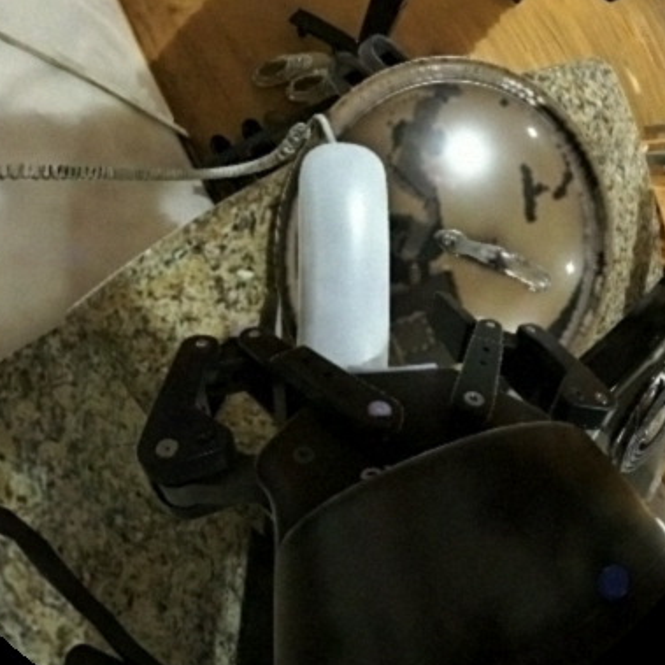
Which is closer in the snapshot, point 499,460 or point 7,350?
point 499,460

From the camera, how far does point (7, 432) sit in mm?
111

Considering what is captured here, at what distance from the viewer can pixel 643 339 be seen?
23.0 centimetres

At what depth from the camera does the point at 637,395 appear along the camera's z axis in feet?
0.795

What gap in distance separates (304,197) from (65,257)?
0.259 m

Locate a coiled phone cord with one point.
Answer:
(121, 172)

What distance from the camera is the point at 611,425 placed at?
24.9 cm

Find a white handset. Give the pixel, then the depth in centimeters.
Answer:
[355, 321], 16.7 centimeters

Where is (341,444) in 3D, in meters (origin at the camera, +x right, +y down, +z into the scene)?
(0.002, 0.027, 0.073)

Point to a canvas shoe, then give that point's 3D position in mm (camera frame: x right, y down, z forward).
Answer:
[286, 69], at (-133, -821, 752)

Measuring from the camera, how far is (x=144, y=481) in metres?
0.207

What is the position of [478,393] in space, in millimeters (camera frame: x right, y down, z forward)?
(38, 17, 78)

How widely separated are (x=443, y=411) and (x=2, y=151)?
0.401m

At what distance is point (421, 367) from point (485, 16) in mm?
1571

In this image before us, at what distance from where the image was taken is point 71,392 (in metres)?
0.175

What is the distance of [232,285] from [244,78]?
103.8cm

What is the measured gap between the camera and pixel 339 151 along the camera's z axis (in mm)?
155

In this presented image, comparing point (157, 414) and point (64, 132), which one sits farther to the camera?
point (64, 132)

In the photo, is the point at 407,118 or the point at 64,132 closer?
the point at 407,118

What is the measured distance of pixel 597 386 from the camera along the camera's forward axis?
0.082 meters
